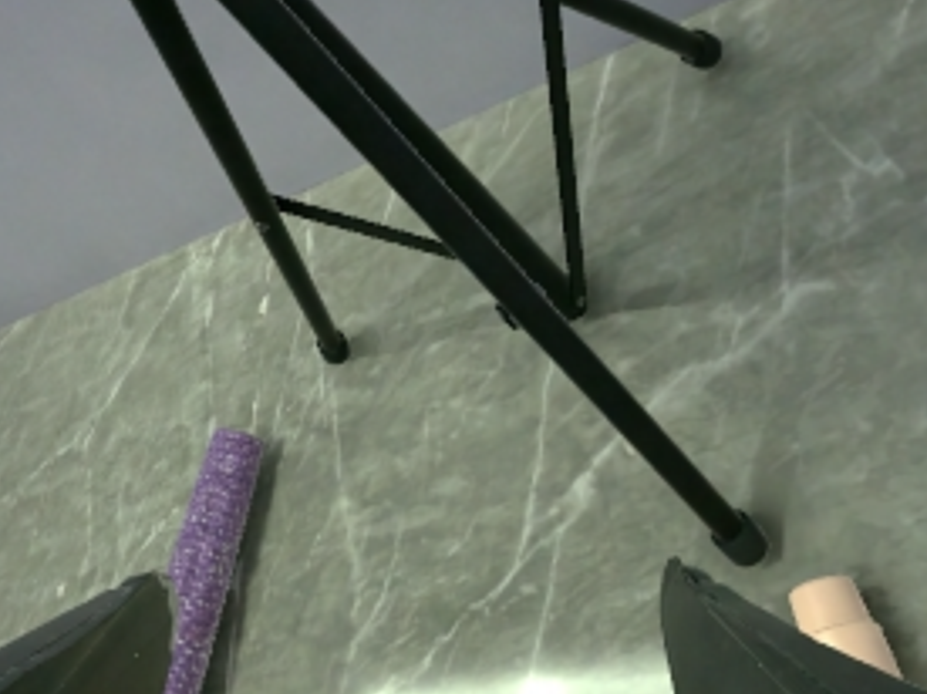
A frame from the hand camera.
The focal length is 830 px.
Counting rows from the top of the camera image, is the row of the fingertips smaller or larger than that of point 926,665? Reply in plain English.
The row number is smaller for the fingertips.

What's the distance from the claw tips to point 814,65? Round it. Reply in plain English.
Distance from the fingertips to point 814,65: 40 cm.

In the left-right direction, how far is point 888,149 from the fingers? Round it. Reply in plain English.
Measured left/right from the fingertips, point 888,149 sits 21 cm right.

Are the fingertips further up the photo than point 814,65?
No.

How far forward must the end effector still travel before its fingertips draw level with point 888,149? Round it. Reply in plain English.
The fingertips would draw level with point 888,149 after a forward move of 27 cm.

